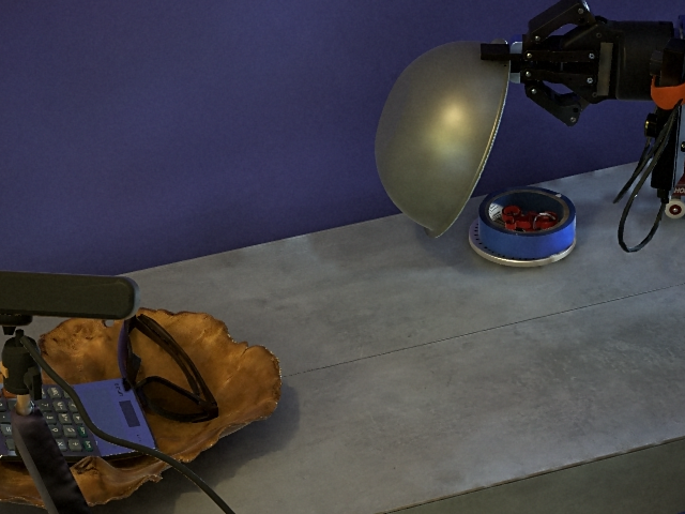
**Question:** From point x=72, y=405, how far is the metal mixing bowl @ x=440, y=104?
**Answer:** about 0.44 metres

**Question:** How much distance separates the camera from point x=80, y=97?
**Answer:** about 2.92 metres

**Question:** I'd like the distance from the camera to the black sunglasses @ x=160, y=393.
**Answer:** about 2.77 metres

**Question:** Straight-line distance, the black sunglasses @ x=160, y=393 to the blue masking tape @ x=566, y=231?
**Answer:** about 0.47 metres

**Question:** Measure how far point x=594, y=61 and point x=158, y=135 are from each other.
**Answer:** about 0.42 metres

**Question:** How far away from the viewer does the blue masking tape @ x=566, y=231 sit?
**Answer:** about 3.02 metres

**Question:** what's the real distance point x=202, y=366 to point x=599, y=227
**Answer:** about 0.47 metres

